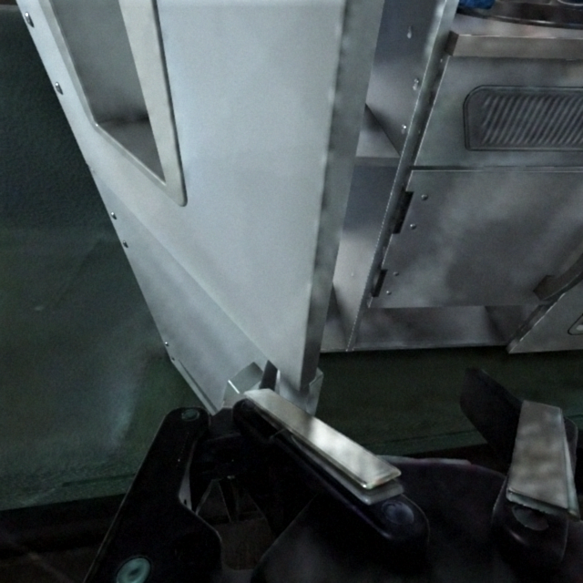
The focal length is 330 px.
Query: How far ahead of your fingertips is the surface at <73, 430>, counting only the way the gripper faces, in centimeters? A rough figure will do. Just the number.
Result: 21
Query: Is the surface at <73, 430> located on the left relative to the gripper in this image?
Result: Yes.
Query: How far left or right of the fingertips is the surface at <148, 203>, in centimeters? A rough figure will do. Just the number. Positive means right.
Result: -12
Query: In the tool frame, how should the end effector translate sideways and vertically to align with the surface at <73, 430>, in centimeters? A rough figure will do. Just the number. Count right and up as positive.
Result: -33, -19
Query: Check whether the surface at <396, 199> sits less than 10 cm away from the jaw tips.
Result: No.
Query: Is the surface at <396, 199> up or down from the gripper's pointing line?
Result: up
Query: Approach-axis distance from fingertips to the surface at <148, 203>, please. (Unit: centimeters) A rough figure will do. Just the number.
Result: 2
